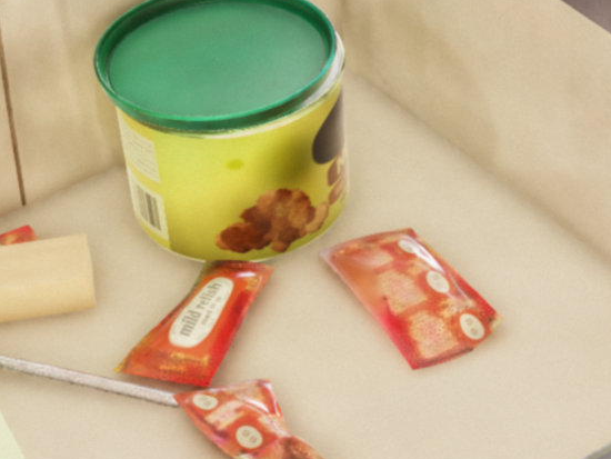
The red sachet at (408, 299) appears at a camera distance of 22 inches.
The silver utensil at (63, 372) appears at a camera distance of 22 inches.
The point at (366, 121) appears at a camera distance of 26 inches.
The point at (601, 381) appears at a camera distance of 21 inches.
